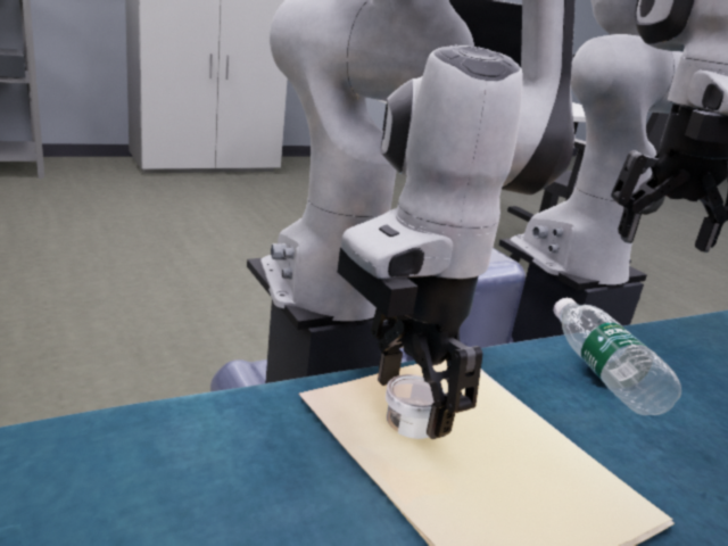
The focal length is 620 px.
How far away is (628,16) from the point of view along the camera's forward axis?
3.197ft

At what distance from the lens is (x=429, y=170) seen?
19.32 inches

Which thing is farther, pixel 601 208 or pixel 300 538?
pixel 601 208

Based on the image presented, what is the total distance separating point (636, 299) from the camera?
1.102 m

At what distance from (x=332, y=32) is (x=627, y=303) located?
28.09 inches

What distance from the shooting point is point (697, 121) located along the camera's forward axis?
61.7cm

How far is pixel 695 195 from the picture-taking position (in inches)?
27.83

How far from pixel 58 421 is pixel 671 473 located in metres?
0.593

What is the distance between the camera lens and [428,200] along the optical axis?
501 millimetres

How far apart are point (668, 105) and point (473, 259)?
0.648m

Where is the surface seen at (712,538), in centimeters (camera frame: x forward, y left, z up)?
(54.3, -30.4, -23.2)

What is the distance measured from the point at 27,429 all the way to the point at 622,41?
0.903m

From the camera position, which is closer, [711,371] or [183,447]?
[183,447]

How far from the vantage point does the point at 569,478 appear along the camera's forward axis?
579mm

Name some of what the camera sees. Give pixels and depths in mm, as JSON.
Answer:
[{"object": "clear plastic bottle", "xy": [621, 354], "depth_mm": 719}]

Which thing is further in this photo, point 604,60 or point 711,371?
point 604,60

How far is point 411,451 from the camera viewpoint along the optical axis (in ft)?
1.937

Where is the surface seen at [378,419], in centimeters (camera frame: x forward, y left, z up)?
(62.9, -1.4, -14.8)
